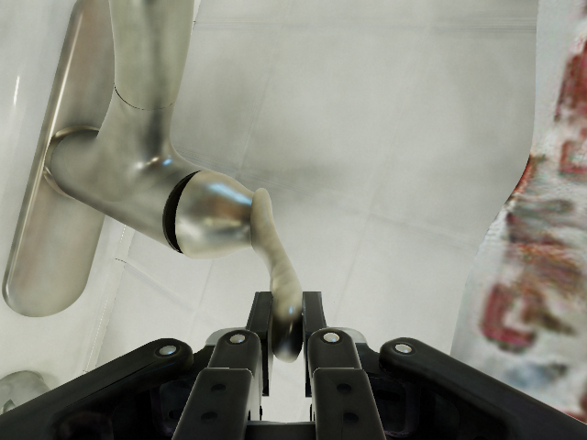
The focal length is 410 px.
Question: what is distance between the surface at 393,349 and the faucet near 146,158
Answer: Approximately 17.5 cm.

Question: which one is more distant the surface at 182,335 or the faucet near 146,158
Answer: The surface at 182,335.

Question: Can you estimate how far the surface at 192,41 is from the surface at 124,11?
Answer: Approximately 21.7 cm.

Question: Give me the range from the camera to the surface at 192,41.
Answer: Approximately 35.8 cm.

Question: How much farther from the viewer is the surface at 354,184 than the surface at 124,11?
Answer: Approximately 9.2 cm.

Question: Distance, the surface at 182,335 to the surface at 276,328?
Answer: Approximately 20.6 cm.

